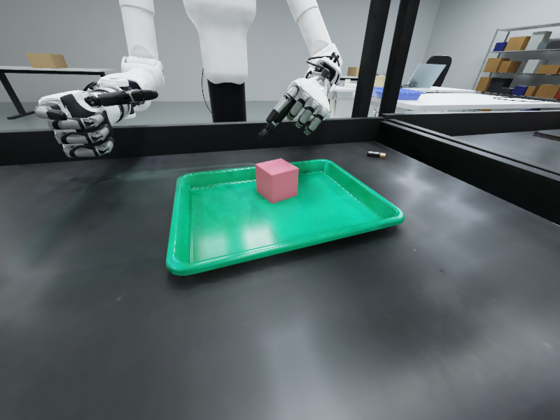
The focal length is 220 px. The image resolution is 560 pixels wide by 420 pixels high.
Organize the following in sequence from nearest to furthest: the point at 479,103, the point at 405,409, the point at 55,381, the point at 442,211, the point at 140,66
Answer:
1. the point at 405,409
2. the point at 55,381
3. the point at 442,211
4. the point at 140,66
5. the point at 479,103

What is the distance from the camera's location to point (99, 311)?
23.9 cm

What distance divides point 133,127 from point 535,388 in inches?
30.65

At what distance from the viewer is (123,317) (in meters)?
0.233

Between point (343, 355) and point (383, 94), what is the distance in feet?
2.718

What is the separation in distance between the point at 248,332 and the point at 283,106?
0.292 m

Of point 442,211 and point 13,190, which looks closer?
point 442,211

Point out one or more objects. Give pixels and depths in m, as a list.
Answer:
- green tray (250, 228): 0.345 m
- pink block (279, 182): 0.387 m

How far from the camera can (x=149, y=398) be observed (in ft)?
0.591

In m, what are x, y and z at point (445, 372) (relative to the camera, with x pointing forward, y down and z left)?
(0.189, 0.137, -0.143)

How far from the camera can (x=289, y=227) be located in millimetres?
346

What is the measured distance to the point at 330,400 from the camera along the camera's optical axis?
17.6cm

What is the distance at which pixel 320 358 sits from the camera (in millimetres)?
199

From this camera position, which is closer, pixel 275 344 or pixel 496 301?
pixel 275 344

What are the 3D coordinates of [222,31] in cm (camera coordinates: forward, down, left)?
(64.0, -53.6, 16.7)

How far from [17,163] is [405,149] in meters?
1.006

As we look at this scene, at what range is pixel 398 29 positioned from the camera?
24.77 inches

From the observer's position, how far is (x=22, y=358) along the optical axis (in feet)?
0.671
